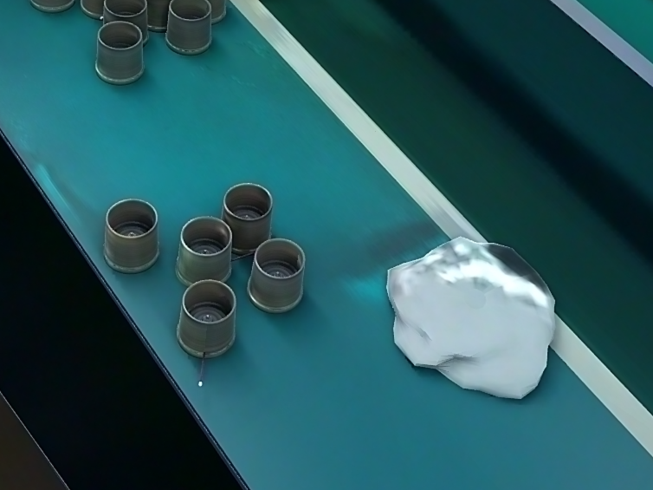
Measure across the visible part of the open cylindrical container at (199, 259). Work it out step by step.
True span ≈ 8.5 cm
Opposite edges: (179, 280), (230, 228)
Span in the image = sqrt((230 - 179)^2 + (280 - 228)^2) = 73 px
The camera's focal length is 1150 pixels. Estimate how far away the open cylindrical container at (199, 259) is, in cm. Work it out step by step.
Depth = focal length * true span / span in the image = 1150 * 8.5 / 73 = 133.9 cm
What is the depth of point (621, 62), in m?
1.75
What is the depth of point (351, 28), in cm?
169.9
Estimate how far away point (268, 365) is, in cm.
125.5
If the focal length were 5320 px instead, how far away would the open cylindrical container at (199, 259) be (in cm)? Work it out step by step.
Depth = focal length * true span / span in the image = 5320 * 8.5 / 73 = 619.5 cm
